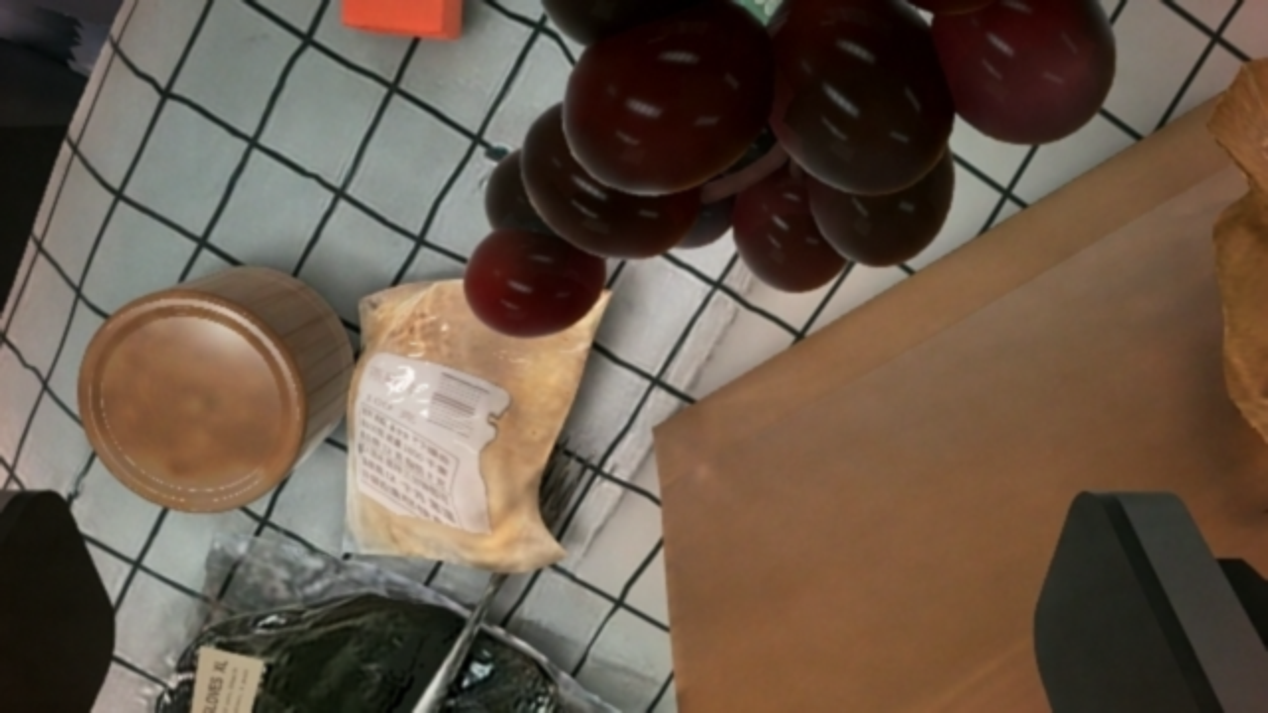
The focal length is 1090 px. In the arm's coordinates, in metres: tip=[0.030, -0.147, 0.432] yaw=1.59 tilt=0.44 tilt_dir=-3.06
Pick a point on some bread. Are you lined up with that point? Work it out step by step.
Bread: pixel (458, 444)
Spot straight below the gripper: (641, 203)
Gap right in the picture ≈ -0.068 m
Gap up in the picture ≈ -0.086 m
Picture right, in the arm's axes = (cos(yaw), sin(yaw)) = (cos(1.59), sin(1.59)) = (-0.019, 1.000)
Picture up, in the arm's axes = (-sin(yaw), cos(yaw)) = (-1.000, -0.019)
Move = gap right * picture right + gap up * picture up = -0.068 * (-0.019, 1.000) + (-0.086) * (-1.000, -0.019) = (0.087, -0.066) m
Target = tip + move = (0.030, -0.147) + (0.087, -0.066) = (0.117, -0.213) m
Length of the move = sqrt(0.087^2 + (-0.066)^2) = 0.109 m
Lined up (within 0.02 m)? 0.109 >= 0.02, so no
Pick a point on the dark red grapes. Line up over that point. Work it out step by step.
Dark red grapes: pixel (767, 137)
Spot straight below the gripper: (641, 203)
Gap right in the picture ≈ 0.021 m
Gap up in the picture ≈ 0.034 m
Picture right, in the arm's axes = (cos(yaw), sin(yaw)) = (cos(1.59), sin(1.59)) = (-0.019, 1.000)
Picture up, in the arm's axes = (-sin(yaw), cos(yaw)) = (-1.000, -0.019)
Move = gap right * picture right + gap up * picture up = 0.021 * (-0.019, 1.000) + 0.034 * (-1.000, -0.019) = (-0.034, 0.020) m
Target = tip + move = (0.030, -0.147) + (-0.034, 0.020) = (-0.004, -0.127) m
Length of the move = sqrt((-0.034)^2 + 0.020^2) = 0.039 m
Lined up already (within 0.02 m)? 0.039 >= 0.02, so no
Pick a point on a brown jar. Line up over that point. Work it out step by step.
Brown jar: pixel (228, 359)
Spot straight below the gripper: (641, 203)
Gap right in the picture ≈ -0.148 m
Gap up in the picture ≈ -0.052 m
Picture right, in the arm's axes = (cos(yaw), sin(yaw)) = (cos(1.59), sin(1.59)) = (-0.019, 1.000)
Picture up, in the arm's axes = (-sin(yaw), cos(yaw)) = (-1.000, -0.019)
Move = gap right * picture right + gap up * picture up = -0.148 * (-0.019, 1.000) + (-0.052) * (-1.000, -0.019) = (0.055, -0.147) m
Target = tip + move = (0.030, -0.147) + (0.055, -0.147) = (0.085, -0.294) m
Length of the move = sqrt(0.055^2 + (-0.147)^2) = 0.157 m
Lined up already (within 0.02 m)? 0.157 >= 0.02, so no
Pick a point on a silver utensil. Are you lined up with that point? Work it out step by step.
Silver utensil: pixel (436, 682)
Spot straight below the gripper: (641, 203)
Gap right in the picture ≈ -0.085 m
Gap up in the picture ≈ -0.198 m
Picture right, in the arm's axes = (cos(yaw), sin(yaw)) = (cos(1.59), sin(1.59)) = (-0.019, 1.000)
Picture up, in the arm's axes = (-sin(yaw), cos(yaw)) = (-1.000, -0.019)
Move = gap right * picture right + gap up * picture up = -0.085 * (-0.019, 1.000) + (-0.198) * (-1.000, -0.019) = (0.200, -0.081) m
Target = tip + move = (0.030, -0.147) + (0.200, -0.081) = (0.230, -0.228) m
Length of the move = sqrt(0.200^2 + (-0.081)^2) = 0.216 m
Lined up (within 0.02 m)? 0.216 >= 0.02, so no
